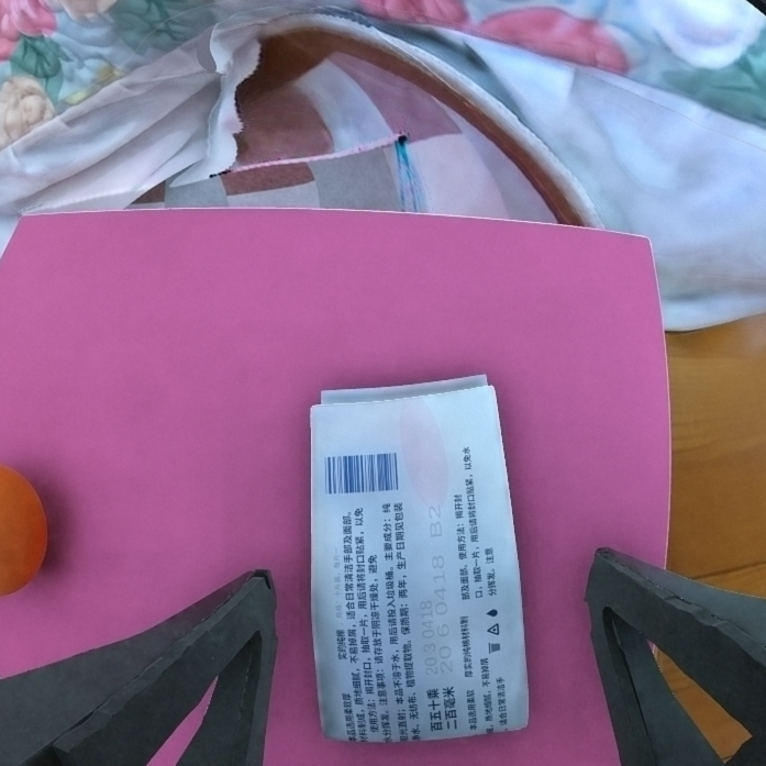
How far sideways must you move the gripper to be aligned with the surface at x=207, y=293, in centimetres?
7 centimetres left.
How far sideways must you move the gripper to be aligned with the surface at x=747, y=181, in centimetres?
13 centimetres right.
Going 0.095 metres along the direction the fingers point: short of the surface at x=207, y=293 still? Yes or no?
No.
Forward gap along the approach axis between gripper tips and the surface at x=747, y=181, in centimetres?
7 centimetres.
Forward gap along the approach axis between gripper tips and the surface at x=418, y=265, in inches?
3 inches.
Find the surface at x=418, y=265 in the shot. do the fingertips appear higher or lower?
Lower.
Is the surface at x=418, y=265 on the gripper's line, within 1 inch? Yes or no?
No.
